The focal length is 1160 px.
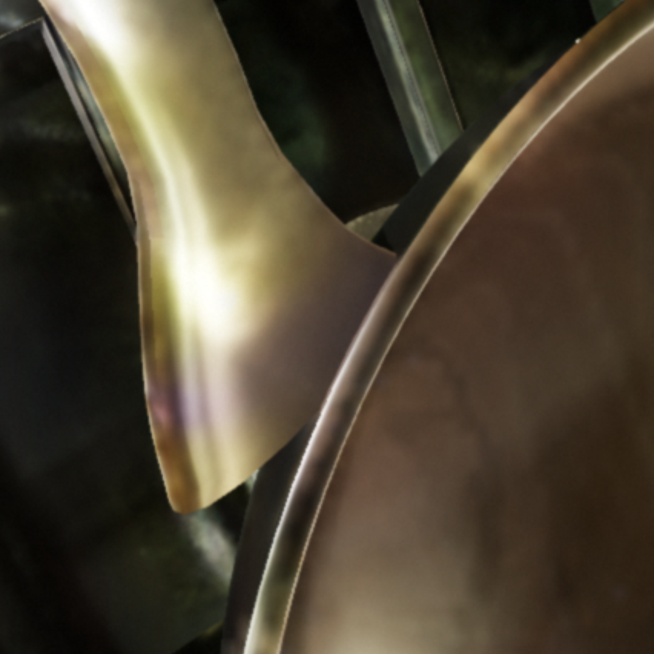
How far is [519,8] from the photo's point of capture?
301mm

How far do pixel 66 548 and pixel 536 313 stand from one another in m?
0.125

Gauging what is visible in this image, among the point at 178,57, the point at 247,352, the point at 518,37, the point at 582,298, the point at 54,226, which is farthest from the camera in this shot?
the point at 518,37

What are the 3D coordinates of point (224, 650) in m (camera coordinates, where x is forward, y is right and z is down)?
(0.172, -0.015, 0.048)

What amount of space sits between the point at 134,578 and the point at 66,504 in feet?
0.087

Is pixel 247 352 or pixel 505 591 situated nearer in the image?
pixel 247 352

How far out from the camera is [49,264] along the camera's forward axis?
0.842 feet

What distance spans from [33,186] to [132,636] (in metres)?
0.112

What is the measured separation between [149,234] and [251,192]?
0.47 inches

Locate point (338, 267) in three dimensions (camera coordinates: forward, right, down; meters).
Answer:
(0.144, 0.001, -0.007)

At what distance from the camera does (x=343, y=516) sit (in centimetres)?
20.6

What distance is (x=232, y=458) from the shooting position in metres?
0.148

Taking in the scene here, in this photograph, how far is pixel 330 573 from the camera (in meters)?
0.207

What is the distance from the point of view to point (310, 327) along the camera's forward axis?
0.145 metres

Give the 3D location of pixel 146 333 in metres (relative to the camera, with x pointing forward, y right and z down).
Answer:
(0.134, -0.021, 0.001)

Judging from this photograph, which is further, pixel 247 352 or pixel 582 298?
pixel 582 298

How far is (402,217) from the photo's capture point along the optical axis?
169 millimetres

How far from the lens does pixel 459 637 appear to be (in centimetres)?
22.4

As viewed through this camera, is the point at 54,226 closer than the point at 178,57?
No

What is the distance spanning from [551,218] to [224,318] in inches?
3.88

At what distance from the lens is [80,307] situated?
26.2 cm

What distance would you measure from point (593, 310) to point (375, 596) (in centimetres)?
6.8

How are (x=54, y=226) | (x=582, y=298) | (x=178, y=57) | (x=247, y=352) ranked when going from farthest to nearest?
(x=54, y=226) → (x=582, y=298) → (x=247, y=352) → (x=178, y=57)
